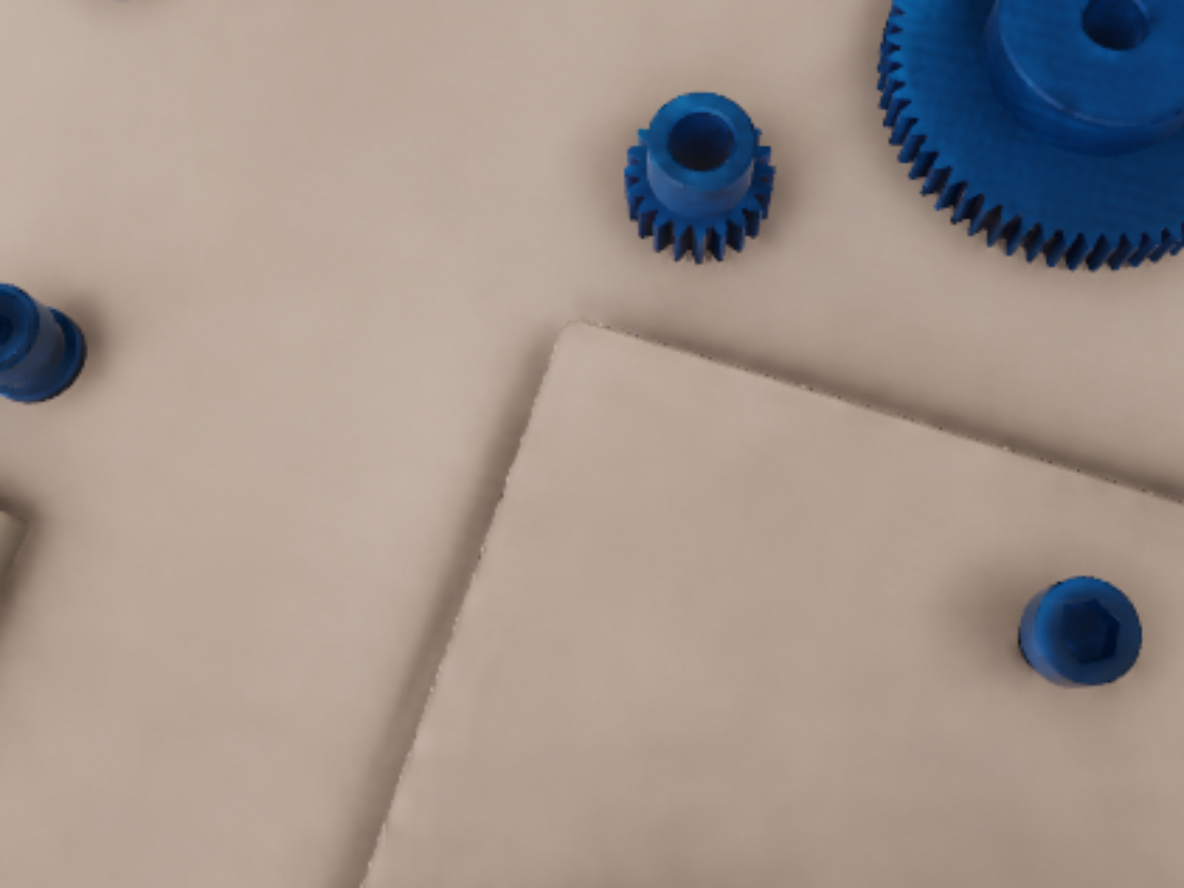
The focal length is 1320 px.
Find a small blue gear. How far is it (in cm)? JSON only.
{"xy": [673, 186], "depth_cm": 18.3}
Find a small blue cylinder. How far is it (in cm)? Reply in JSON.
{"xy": [1067, 653], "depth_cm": 15.6}
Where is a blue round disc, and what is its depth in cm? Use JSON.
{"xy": [1182, 91], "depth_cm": 18.7}
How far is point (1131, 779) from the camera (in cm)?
16.6
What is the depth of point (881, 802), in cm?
16.5
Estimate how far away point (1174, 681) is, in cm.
17.0
